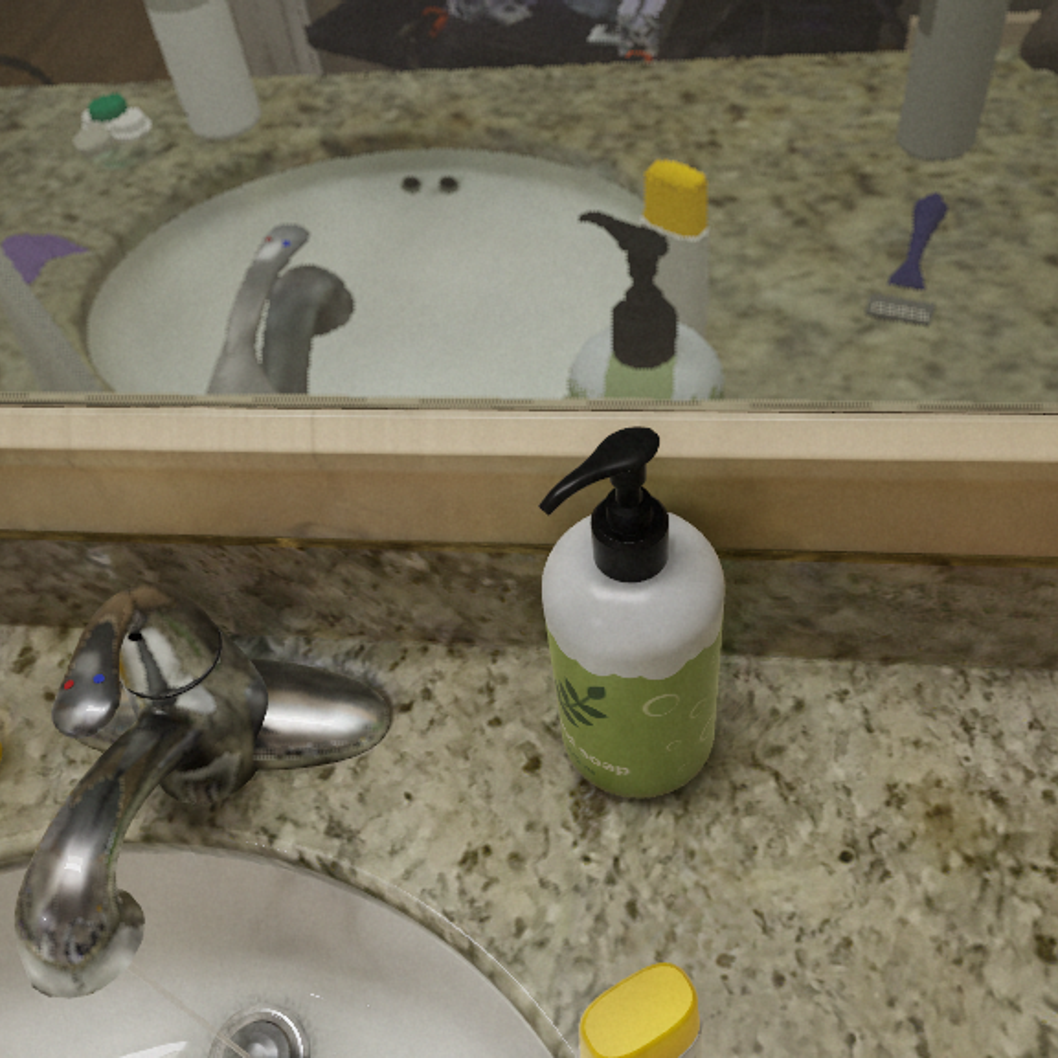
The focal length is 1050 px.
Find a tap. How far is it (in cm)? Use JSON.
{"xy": [149, 739], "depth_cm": 41.6}
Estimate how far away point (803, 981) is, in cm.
39.6
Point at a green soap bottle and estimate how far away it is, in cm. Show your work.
Pixel: (601, 645)
Edge pixels: (551, 659), (719, 652)
Size in pixels = √((719 - 551)² + (659 - 652)²) = 168 px
Actual size ≈ 6.3 cm
Depth = focal length · actual size / size in pixels = 1050 · 6.3 / 168 = 39.4 cm
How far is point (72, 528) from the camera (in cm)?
46.8
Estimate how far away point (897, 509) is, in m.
0.398
